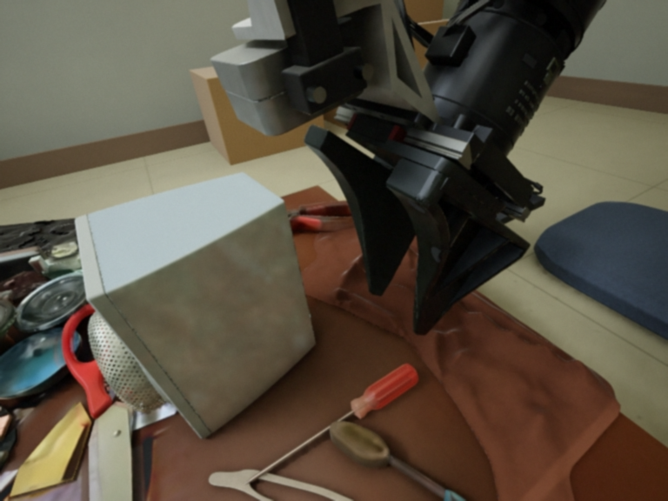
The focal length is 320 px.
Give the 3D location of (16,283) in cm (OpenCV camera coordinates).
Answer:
(-38.6, 4.0, 39.3)

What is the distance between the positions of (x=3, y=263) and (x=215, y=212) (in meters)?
0.717

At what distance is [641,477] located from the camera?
0.204m

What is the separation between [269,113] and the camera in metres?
0.103

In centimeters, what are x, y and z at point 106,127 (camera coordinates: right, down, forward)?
(-91.5, -49.5, 129.7)

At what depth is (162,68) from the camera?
1.293 m

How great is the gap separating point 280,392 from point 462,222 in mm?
210

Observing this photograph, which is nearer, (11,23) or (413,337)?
(413,337)

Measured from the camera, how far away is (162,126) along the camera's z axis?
1.391 metres

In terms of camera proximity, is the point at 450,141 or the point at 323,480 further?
the point at 323,480

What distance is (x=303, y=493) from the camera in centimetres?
21.1

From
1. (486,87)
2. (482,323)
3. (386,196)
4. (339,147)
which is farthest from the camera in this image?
(482,323)

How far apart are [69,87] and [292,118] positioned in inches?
60.93

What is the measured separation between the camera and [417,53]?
1.327 m

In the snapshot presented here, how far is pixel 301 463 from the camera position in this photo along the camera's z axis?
0.225 metres

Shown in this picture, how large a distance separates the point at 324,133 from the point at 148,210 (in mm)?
136

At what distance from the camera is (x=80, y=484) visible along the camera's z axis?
0.225 meters
